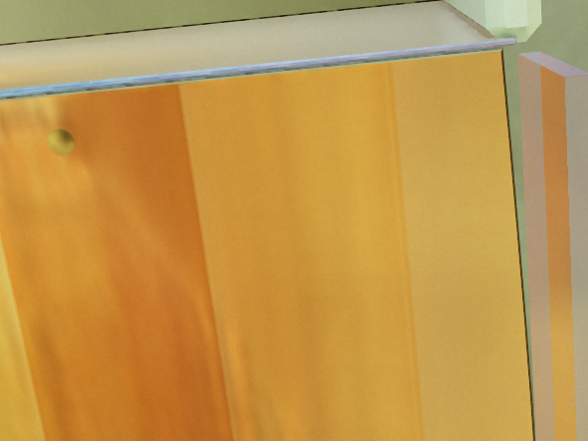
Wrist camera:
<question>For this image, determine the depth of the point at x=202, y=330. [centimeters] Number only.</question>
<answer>15.0</answer>
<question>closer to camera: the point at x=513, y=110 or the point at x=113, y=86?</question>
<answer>point at x=113, y=86</answer>
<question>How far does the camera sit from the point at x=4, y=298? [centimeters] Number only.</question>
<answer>15.0</answer>
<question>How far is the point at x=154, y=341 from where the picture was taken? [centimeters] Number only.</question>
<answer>15.1</answer>
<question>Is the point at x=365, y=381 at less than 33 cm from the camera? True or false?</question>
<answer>true</answer>
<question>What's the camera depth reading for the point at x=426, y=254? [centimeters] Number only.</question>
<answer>14.4</answer>
